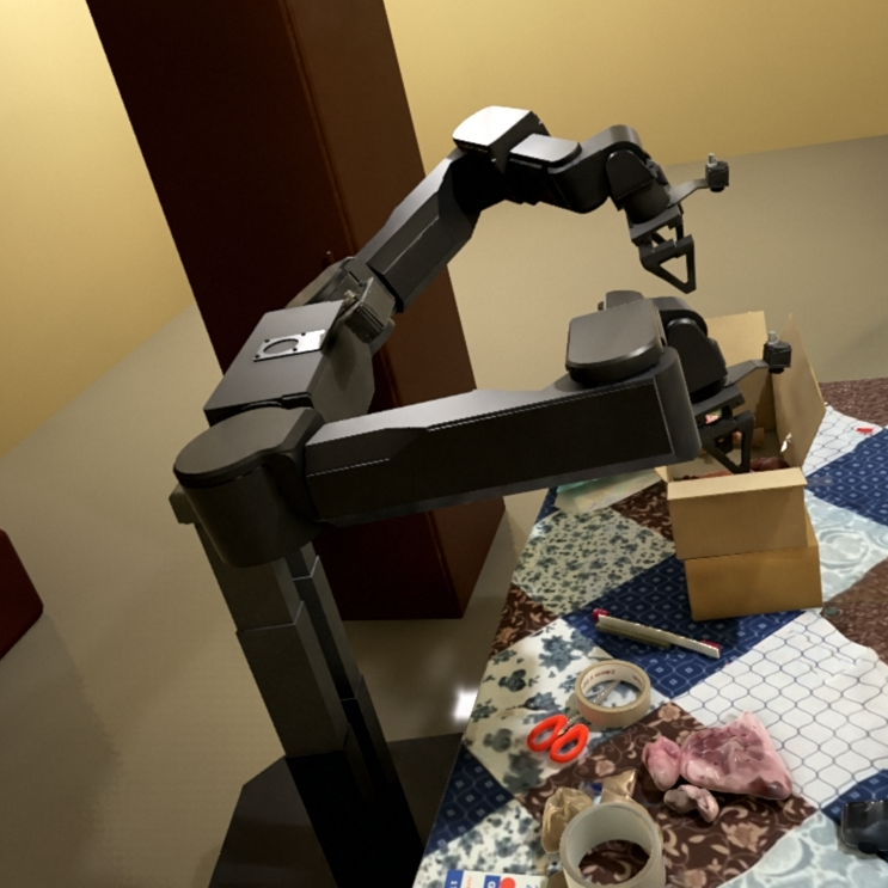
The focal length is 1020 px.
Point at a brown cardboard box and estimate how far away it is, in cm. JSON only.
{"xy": [766, 580], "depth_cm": 116.3}
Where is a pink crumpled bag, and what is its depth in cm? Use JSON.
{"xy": [746, 743], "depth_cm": 99.6}
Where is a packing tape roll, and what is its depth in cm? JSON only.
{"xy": [614, 820], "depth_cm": 91.9}
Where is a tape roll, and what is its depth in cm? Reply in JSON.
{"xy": [643, 684], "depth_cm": 109.7}
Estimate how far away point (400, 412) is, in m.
0.917
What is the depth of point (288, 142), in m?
1.930
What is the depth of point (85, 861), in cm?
201.8
